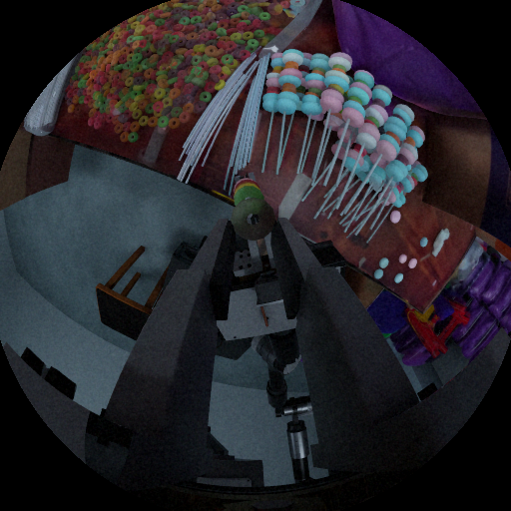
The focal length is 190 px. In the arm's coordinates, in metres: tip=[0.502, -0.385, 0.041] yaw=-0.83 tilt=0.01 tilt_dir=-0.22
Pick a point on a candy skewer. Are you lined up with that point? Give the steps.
Candy skewer: at (380, 96)
Going straight down, the gripper lands at: (251, 213)
Gap right in the picture ≈ 0.154 m
Gap up in the picture ≈ 0.133 m
Picture right, in the arm's axes = (cos(yaw), sin(yaw)) = (cos(-0.83), sin(-0.83)) = (0.675, -0.738)
Picture up, in the arm's axes = (-sin(yaw), cos(yaw)) = (0.738, 0.675)
Move = gap right · picture right + gap up · picture up = 0.154 · (0.675, -0.738) + 0.133 · (0.738, 0.675) = (0.202, -0.024) m
New position = tip + move = (0.502, -0.385) + (0.202, -0.024) = (0.704, -0.409) m
Distance to move = √(0.202² + (-0.024)²) = 0.203 m
Lined up (within 0.02 m)? 0.203 ≥ 0.02, so no
